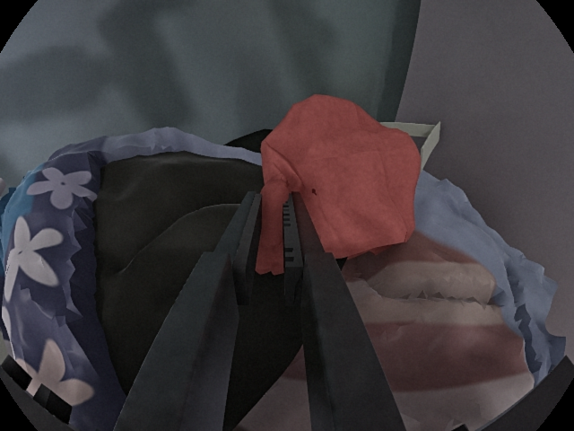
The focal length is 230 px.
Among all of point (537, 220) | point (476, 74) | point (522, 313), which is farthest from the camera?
point (476, 74)

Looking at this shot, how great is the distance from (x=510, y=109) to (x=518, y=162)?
54 millimetres

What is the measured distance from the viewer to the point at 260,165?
8.01 inches

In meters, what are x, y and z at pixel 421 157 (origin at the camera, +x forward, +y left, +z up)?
(0.173, -0.120, 0.052)

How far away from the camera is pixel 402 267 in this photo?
0.121 m

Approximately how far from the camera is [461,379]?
6.4cm

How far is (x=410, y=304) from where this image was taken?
101 millimetres

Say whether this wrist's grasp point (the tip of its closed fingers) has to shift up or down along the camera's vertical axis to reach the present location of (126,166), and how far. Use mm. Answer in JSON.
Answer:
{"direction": "up", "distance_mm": 34}

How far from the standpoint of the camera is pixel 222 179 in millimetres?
162

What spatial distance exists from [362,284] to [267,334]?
7.6cm

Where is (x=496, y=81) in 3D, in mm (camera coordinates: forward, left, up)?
(129, -212, 135)

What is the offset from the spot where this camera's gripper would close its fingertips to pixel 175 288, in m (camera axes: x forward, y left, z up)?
(-0.005, 0.046, -0.038)

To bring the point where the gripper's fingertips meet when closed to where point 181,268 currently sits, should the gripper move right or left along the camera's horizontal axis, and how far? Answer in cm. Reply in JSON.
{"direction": "left", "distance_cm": 4.4}

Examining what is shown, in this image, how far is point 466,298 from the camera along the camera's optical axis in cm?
10.3

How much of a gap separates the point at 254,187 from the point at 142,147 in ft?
0.364

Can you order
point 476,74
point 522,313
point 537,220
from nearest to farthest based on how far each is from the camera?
point 522,313, point 537,220, point 476,74

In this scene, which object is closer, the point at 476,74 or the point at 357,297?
the point at 357,297

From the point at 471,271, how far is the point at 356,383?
135 mm

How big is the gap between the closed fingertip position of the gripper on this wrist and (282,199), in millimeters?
15

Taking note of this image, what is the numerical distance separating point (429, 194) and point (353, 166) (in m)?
0.084

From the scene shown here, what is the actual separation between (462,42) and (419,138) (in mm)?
152

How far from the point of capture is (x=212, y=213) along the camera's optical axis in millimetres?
113

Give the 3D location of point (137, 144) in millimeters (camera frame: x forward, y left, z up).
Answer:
(170, 137, 65)

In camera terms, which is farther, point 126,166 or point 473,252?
point 126,166

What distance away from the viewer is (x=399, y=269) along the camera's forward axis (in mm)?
121

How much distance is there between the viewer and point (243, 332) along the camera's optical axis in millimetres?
93

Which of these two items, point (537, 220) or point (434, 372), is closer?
point (434, 372)
